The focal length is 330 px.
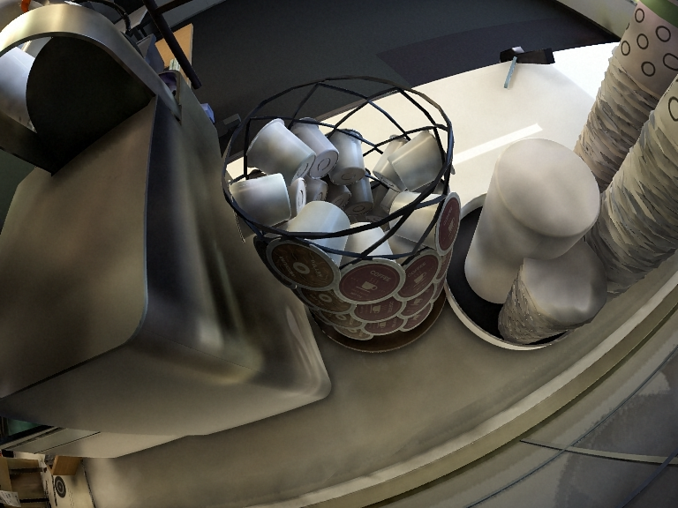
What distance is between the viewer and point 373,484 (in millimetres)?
259

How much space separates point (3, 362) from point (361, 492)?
310 millimetres

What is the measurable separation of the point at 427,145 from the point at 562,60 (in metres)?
0.760

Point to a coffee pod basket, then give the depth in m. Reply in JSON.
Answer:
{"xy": [346, 299], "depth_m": 0.235}

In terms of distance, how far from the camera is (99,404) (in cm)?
15.3

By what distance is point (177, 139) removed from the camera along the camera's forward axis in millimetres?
212

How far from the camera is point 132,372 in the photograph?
128 millimetres

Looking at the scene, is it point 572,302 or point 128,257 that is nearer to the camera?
point 128,257

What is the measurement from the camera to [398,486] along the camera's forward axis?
250 mm

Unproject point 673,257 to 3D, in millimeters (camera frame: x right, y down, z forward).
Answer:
(571, 5, 350)

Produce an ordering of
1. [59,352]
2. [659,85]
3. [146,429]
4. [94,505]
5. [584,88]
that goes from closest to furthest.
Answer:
[59,352] < [659,85] < [146,429] < [94,505] < [584,88]

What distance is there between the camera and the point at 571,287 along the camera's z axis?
0.741 ft

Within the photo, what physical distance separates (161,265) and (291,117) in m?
0.193

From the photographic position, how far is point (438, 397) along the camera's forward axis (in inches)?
14.31

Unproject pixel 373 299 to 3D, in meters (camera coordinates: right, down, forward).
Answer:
(0.026, 0.033, 0.238)

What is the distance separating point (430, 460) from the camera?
264 millimetres

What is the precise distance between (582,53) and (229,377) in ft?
3.566

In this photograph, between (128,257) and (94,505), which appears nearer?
(128,257)
